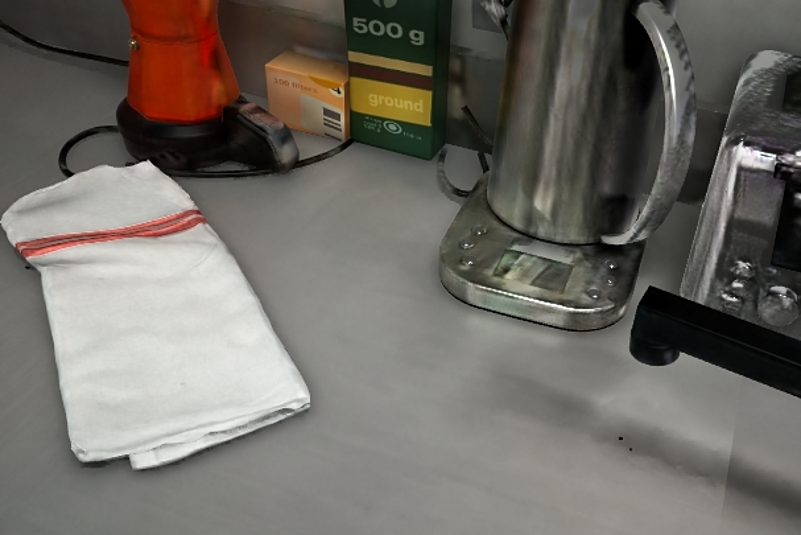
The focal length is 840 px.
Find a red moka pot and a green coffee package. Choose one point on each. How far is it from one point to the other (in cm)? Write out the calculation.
Red moka pot: pixel (185, 75), depth ≈ 77.4 cm
Green coffee package: pixel (417, 56), depth ≈ 81.4 cm
Difference across the image ≈ 21.1 cm
Depth difference = 81.4 − 77.4 = 4.0 cm
Total distance = √(difference across the image² + depth difference²) = √(21.1² + 4.0²) = 21.5 cm
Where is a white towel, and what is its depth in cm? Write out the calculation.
Pixel: (127, 334)
Edges: (54, 345), (242, 272)
Span in pixels = √((242 − 54)² + (345 − 272)²) = 202 px
True span ≈ 14.5 cm
Depth = focal length × true span ÷ span in pixels = 840 × 14.5 ÷ 202 = 60.3 cm
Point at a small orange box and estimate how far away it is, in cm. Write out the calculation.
Pixel: (296, 77)
Edges: (266, 84), (349, 104)
Span in pixels = √((349 − 266)² + (104 − 84)²) = 85 px
True span ≈ 9.3 cm
Depth = focal length × true span ÷ span in pixels = 840 × 9.3 ÷ 85 = 91.9 cm
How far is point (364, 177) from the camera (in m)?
0.843
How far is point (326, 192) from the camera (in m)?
0.815
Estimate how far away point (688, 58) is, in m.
0.598
